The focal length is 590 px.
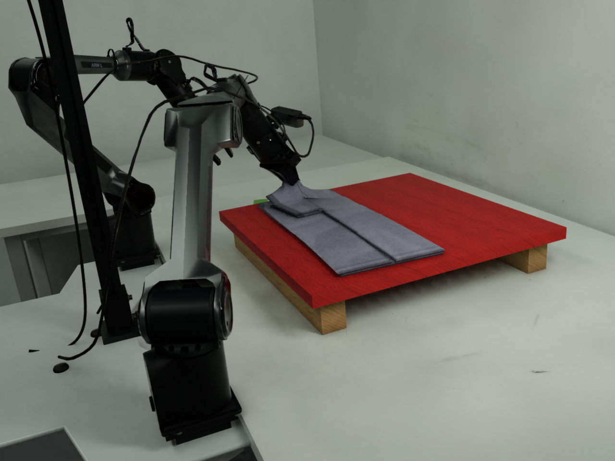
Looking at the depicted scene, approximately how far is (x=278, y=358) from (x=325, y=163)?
1174 mm

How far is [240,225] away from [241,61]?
125.1cm

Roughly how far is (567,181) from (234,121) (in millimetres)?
763

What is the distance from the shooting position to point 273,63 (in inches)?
88.66

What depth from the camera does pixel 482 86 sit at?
4.640 ft

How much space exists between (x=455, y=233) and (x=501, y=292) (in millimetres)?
123

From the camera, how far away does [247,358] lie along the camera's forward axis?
32.41 inches

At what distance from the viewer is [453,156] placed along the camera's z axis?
1584mm

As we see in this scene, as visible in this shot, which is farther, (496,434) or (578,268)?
(578,268)

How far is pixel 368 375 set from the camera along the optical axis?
2.498 ft

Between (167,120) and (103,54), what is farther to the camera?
(103,54)

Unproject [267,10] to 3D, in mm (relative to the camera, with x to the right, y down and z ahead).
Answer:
(-146, -811, 2187)

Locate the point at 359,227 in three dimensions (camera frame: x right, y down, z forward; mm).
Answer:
(90, -5, 1032)

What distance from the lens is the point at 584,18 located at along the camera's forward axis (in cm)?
110.3

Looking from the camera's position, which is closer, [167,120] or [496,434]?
[496,434]

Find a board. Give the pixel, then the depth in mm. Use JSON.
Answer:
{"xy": [432, 215], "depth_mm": 1092}

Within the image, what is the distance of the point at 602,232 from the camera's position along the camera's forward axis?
1.151 metres

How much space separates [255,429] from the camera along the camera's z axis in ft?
2.228
